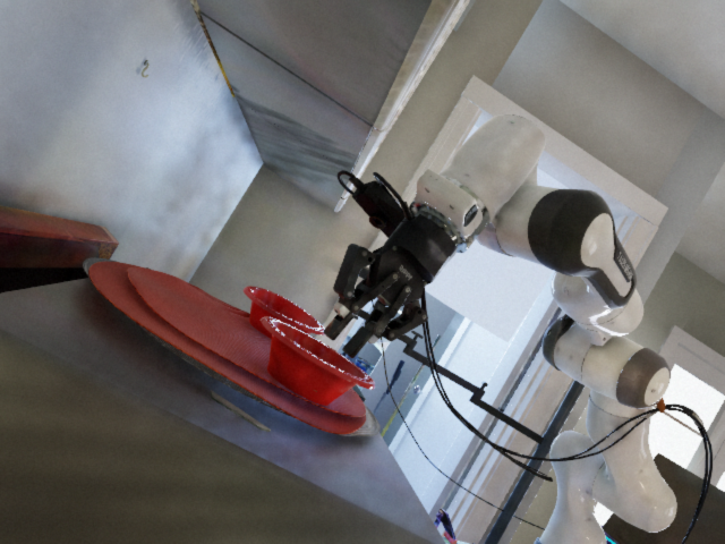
**Please report the distance between the lens and the red bowl seen at <316, 367>. In cm, please. Answer in a sentence.**
The scene depth at the red bowl seen at <316, 367> is 48.5 centimetres.

**Depth check: which is nearer the camera, the grey woven placemat seen at <368, 428> or the thin flat strip seen at <248, 417>? Answer in a sentence.**
In the depth comparison of the grey woven placemat seen at <368, 428> and the thin flat strip seen at <248, 417>, the closer one is the thin flat strip.

**Which is the far one, the point at <360, 146> or the point at <651, 28>? Answer in a sentence.**
Of the pair the point at <360, 146> and the point at <651, 28>, the one farther out is the point at <651, 28>.

**I'd like the distance from the camera to the point at <478, 218>. In cm, please. Tell me briefly.**
The depth of the point at <478, 218> is 53.1 centimetres.

**I'd like the distance from the camera to the point at <88, 100>. In cm, please. Answer in a sentence.**
Measured from the camera, the point at <88, 100> is 56.9 centimetres away.

**distance camera the point at <66, 254>
In cm, please. Answer in a sentence.**
From where the picture was taken, the point at <66, 254> is about 64.0 centimetres away.

**At what distance from the camera does the point at <458, 438> appear in cm? Answer in a sentence.**
Measured from the camera, the point at <458, 438> is 207.7 centimetres away.

**The point at <66, 254> from the grey woven placemat seen at <368, 428>, distance in cm? Answer in a sentence.**
The real-world distance between the point at <66, 254> and the grey woven placemat seen at <368, 428> is approximately 46.9 centimetres.

